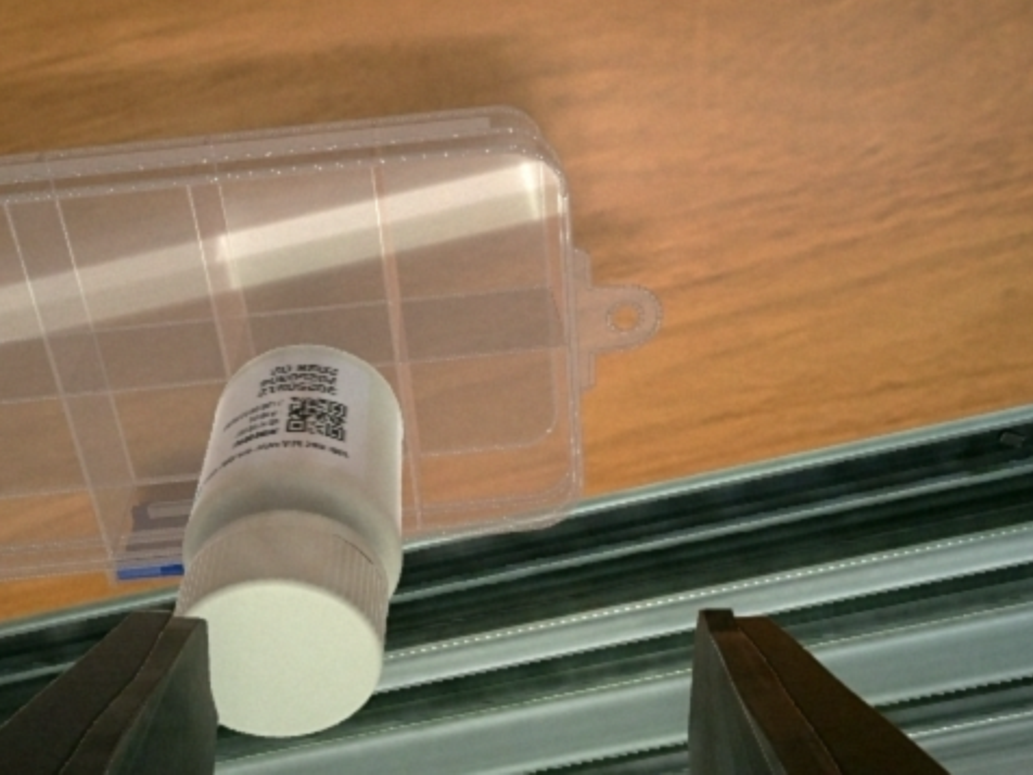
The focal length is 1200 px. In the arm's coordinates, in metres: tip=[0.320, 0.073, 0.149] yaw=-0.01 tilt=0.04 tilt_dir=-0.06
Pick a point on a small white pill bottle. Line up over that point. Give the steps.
Small white pill bottle: pixel (296, 446)
Going straight down, the gripper lands at: (432, 252)
Gap right in the image ≈ -0.018 m
Gap up in the image ≈ -0.014 m
Image right, in the arm's axes = (cos(yaw), sin(yaw)) = (cos(-0.01), sin(-0.01)) = (1.000, -0.010)
Image up, in the arm's axes = (-sin(yaw), cos(yaw)) = (0.010, 1.000)
Move = gap right * image right + gap up * image up = -0.018 * (1.000, -0.010) + (-0.014) * (0.010, 1.000) = (-0.018, -0.014) m
Target = tip + move = (0.320, 0.073) + (-0.018, -0.014) = (0.302, 0.059) m
Distance to move = sqrt((-0.018)^2 + (-0.014)^2) = 0.023 m
Lined up to begin with (within 0.02 m)? 0.023 >= 0.02, so no
